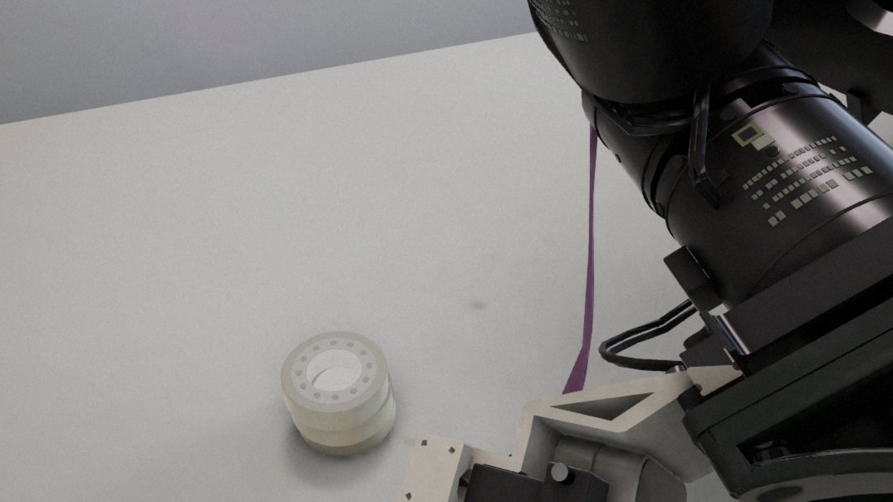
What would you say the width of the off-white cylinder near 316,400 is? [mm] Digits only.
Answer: 48
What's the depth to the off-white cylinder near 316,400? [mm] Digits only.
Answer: 310
